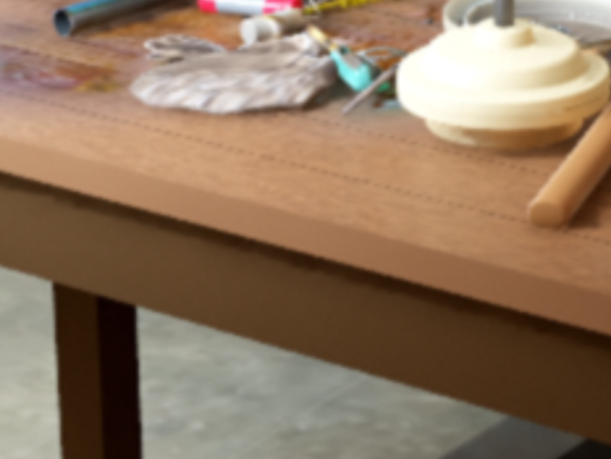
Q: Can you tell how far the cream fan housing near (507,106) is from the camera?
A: Close to 8.6 feet.
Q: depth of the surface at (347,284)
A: It's about 8.3 feet away.
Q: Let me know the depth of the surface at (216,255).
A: Close to 8.6 feet.
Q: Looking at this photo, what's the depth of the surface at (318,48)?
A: Somewhere near 9.4 feet.
